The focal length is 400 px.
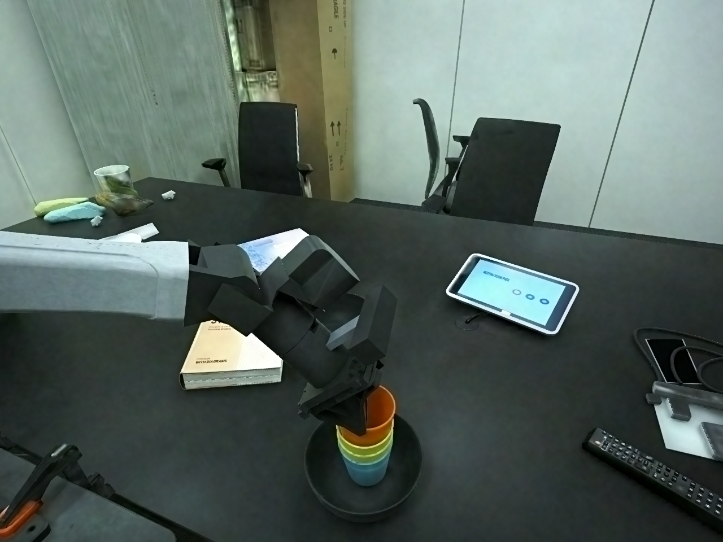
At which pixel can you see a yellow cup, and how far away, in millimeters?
(357, 451), 515 millimeters

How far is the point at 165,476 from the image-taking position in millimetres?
614

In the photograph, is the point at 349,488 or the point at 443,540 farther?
the point at 349,488

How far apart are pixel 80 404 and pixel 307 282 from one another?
2.061 ft

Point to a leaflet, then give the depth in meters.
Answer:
[675,428], 0.671 meters

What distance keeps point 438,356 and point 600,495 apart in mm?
350

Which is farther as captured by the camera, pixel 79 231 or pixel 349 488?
pixel 79 231

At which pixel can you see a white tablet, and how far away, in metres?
[526, 286], 0.940 metres

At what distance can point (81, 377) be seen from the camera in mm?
799

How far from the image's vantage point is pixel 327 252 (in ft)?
1.274

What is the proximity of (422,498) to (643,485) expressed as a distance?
32.6 centimetres

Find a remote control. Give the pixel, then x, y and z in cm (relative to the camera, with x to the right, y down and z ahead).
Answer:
(669, 488), at (43.7, 30.9, 56.5)

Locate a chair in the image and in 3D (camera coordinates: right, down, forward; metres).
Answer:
[309,169], at (-0.285, -0.552, 2.164)

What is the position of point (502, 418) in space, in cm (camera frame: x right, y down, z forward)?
(24.7, 25.9, 69.7)

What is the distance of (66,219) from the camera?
58.84 inches

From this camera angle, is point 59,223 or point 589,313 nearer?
point 589,313

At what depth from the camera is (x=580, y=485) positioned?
0.592 m

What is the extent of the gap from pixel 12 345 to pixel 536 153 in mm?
1850

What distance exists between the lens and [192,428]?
0.689 m

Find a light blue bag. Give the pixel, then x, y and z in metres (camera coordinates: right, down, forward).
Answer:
(73,213), at (-1.086, -0.218, 1.498)

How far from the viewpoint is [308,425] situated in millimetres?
690

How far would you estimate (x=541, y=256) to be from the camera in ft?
3.956

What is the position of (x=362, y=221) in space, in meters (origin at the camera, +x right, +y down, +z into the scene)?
(0.003, -0.184, 1.463)
